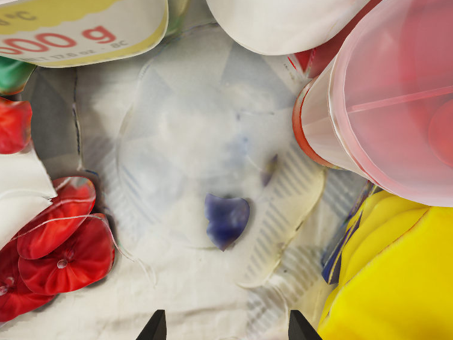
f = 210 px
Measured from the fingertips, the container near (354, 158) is 8.2 cm away.
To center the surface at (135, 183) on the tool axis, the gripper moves 7.1 cm to the left and 1.6 cm up.
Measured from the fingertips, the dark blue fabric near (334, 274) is 11.7 cm away.
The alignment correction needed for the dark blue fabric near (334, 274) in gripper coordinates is 8.4 cm to the right and 4.7 cm down.
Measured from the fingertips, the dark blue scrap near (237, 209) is 8.1 cm away.
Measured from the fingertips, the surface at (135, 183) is 11.7 cm away.
